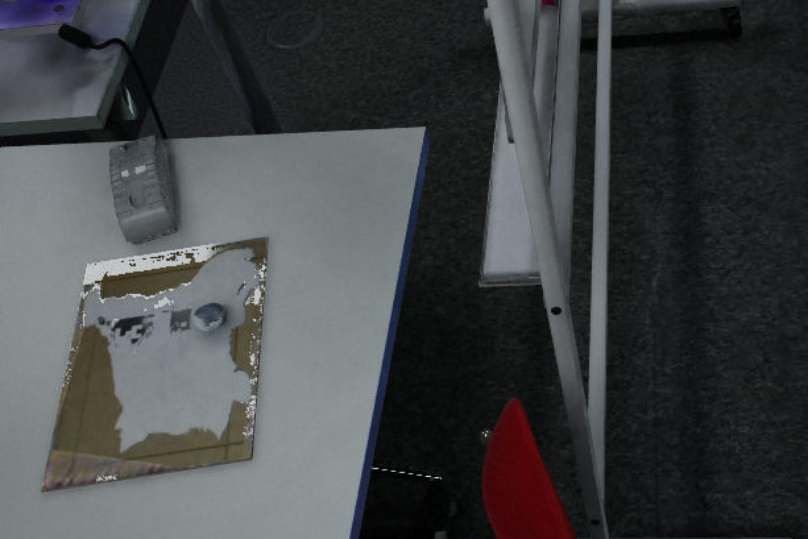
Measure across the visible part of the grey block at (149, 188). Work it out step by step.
Real size ≈ 6.8 cm
Edges: (112, 194), (171, 186)
Size in the image = √((171 − 112)² + (194 − 186)²) = 60 px
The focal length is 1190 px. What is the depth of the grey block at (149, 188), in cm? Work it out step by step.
Depth = focal length × real size / size in the image = 1190 × 6.8 / 60 = 134.9 cm
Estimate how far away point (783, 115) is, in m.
2.364
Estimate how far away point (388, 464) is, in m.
1.844
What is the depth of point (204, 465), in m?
1.147
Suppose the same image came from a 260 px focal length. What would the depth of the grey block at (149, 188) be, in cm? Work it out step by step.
Depth = focal length × real size / size in the image = 260 × 6.8 / 60 = 29.5 cm
